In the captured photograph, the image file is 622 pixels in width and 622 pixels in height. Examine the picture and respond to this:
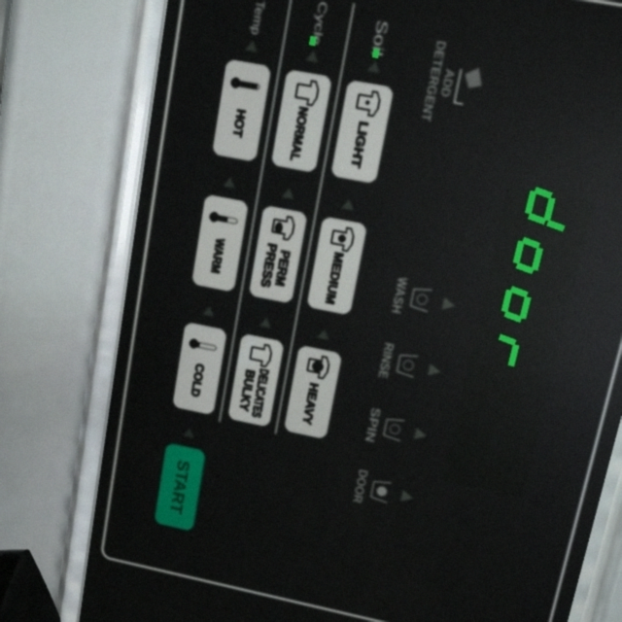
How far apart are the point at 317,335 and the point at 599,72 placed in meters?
0.094

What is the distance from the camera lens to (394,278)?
180 millimetres

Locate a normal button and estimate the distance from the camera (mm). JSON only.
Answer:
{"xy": [297, 148], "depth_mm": 178}

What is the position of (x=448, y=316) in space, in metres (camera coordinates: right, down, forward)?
(0.035, 0.001, 0.180)

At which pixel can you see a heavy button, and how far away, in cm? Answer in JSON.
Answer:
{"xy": [314, 418], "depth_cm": 18.7}

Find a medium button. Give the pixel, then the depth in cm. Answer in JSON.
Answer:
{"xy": [330, 264], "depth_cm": 18.1}

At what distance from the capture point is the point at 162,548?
19.7 centimetres

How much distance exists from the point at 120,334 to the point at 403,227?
0.081 meters

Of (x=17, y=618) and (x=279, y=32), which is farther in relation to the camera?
(x=279, y=32)

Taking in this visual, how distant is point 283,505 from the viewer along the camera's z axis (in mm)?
192

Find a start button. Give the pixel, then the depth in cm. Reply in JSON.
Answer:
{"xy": [183, 488], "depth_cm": 19.4}

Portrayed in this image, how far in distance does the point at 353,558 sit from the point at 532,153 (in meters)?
0.116

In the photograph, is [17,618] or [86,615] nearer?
[17,618]

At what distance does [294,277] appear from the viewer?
0.182 m

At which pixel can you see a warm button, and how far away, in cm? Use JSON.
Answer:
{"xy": [222, 259], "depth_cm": 18.4}

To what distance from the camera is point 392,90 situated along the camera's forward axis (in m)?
0.173

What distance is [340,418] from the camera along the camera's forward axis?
186mm

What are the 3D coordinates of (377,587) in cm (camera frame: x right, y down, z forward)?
(1.8, 7.6, 19.2)

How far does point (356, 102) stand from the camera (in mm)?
175

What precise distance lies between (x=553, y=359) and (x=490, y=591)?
0.065m

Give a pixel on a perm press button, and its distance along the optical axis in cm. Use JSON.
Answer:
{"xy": [282, 239], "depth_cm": 18.1}

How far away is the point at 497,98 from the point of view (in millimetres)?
171

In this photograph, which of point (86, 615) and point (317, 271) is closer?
point (317, 271)
